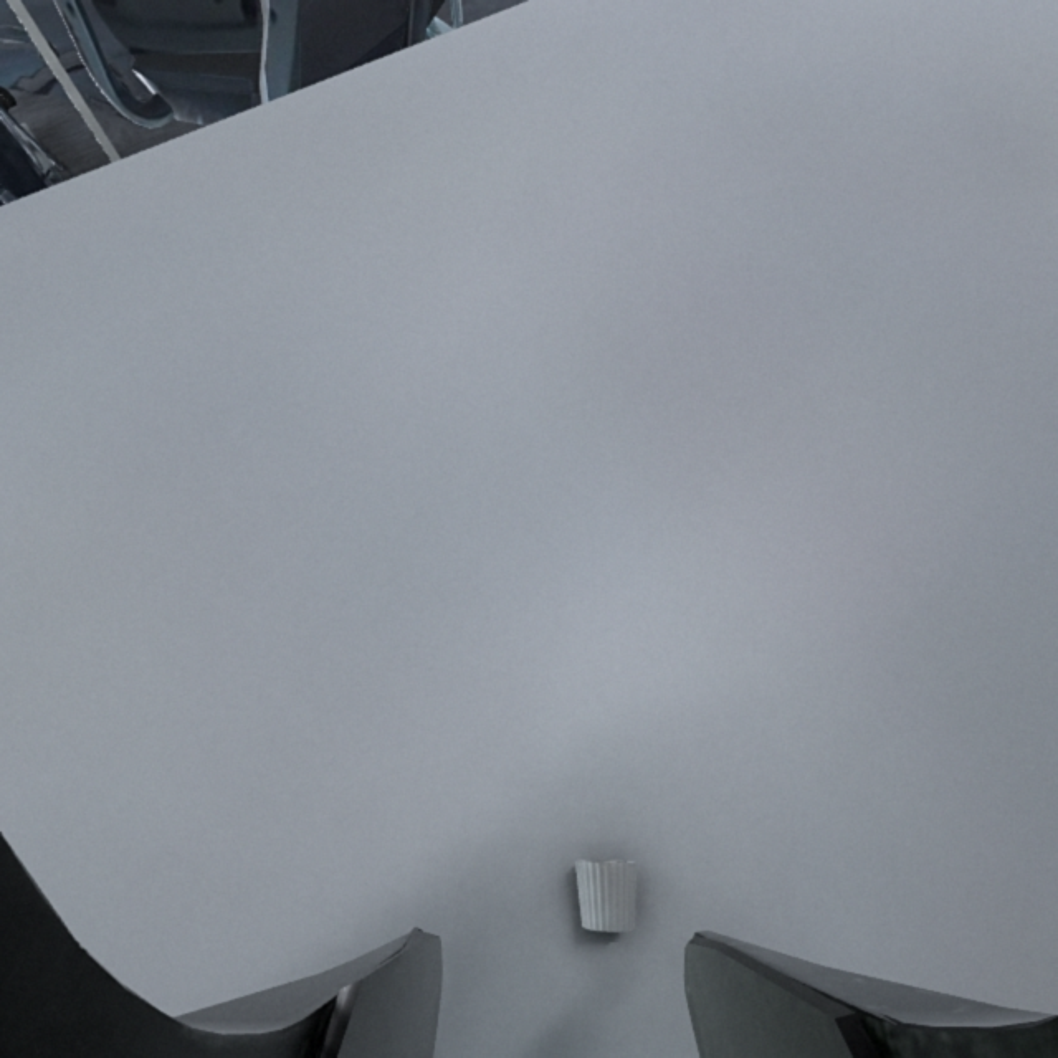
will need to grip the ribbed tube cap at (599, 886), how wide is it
15 mm
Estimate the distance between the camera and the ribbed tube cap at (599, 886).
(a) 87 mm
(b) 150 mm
(b) 150 mm
